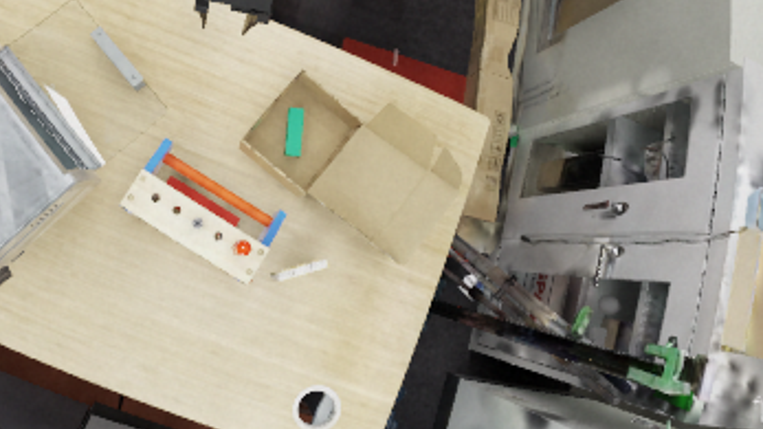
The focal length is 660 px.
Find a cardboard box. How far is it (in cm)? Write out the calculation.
Position in the image: (392, 201)
Edges: (274, 101), (441, 217)
Span in the image = sqrt((441 - 274)^2 + (217 - 101)^2) = 203 px
Real span ≈ 37.7 cm
Distance from the camera = focal length * real span / span in the image = 660 * 37.7 / 203 = 122.6 cm
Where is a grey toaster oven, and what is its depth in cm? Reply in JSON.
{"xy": [23, 183], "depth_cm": 91.1}
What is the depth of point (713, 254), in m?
1.12
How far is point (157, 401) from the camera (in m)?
1.16
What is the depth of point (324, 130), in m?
1.25
